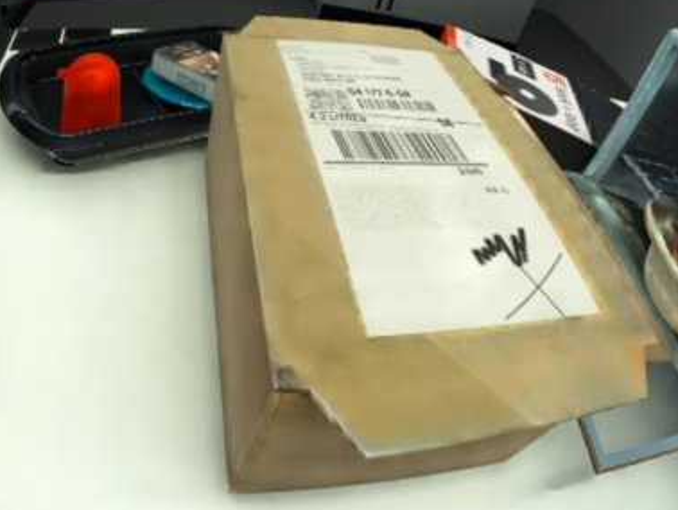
Query: What's the distance to the brown cardboard box at column 431, row 246 from the camera position?
Result: 0.198 m
Query: what depth is the surface at column 447, row 42 at
Result: 0.531 m
Query: Is the surface at column 70, row 162 more distant from the camera than 0.5 m?
Result: No
Query: Is it the surface at column 395, row 255 or the surface at column 476, row 126 that's closer to the camera?
Result: The surface at column 395, row 255
Query: Looking at this photo, what's the depth of the surface at column 15, row 194?
Result: 0.296 m
Query: What is the range offset of the surface at column 485, row 124 behind the surface at column 95, row 457?
Result: 0.058 m
